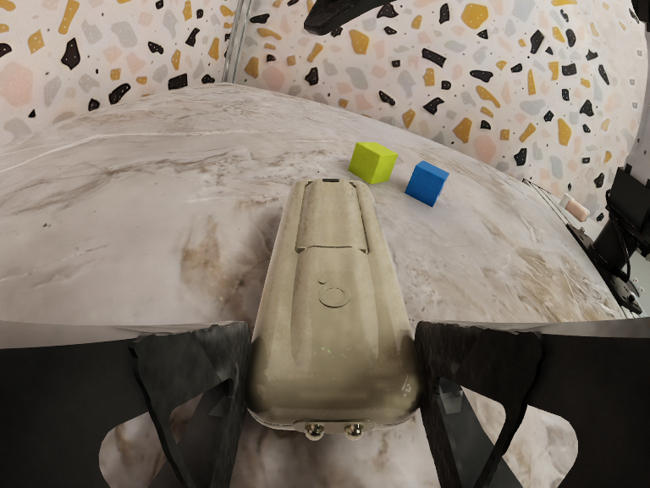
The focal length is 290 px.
1. Is the blue cube at (x=428, y=191) further back in the scene than pixel (x=506, y=456)?
Yes.
2. Give the 3D distance separating the blue cube at (x=428, y=191) and the lime green cube at (x=367, y=159).
The distance of the blue cube at (x=428, y=191) from the lime green cube at (x=367, y=159) is about 6.2 cm.
3. Which is farther out, pixel (x=282, y=188) or the lime green cube at (x=367, y=159)?
Between pixel (x=282, y=188) and the lime green cube at (x=367, y=159), the object deeper in the scene is the lime green cube at (x=367, y=159).
4. Is pixel (x=41, y=117) set back farther from the camera than pixel (x=301, y=224)?
Yes.
5. Pixel (x=140, y=154) is it farther from camera than pixel (x=275, y=456)?
Yes.
6. distance from camera to pixel (x=515, y=266)?
The camera is separated from pixel (x=515, y=266) by 21.1 cm.
